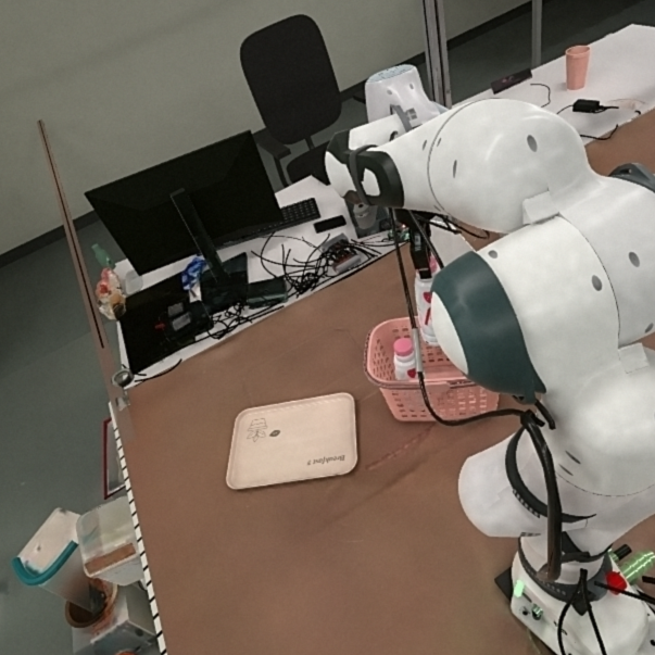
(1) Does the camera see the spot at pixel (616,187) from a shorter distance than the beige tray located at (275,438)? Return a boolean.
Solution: True
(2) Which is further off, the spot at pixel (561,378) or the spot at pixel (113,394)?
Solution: spot at pixel (113,394)
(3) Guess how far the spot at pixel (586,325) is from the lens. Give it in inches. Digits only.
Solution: 13.2
